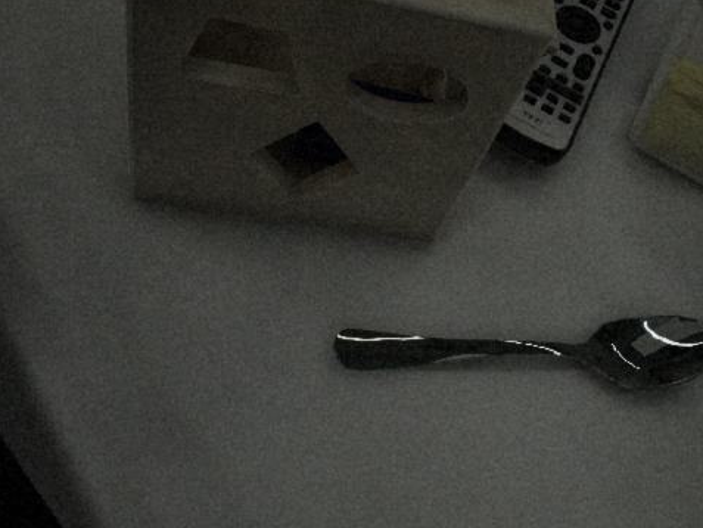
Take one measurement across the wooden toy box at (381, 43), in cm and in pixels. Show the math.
Real size ≈ 14.7 cm
Edges: (126, 43), (558, 43)
Size in pixels = 558 - 126 = 432 px
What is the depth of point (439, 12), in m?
0.262
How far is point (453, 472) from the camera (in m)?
0.326
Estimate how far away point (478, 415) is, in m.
0.343
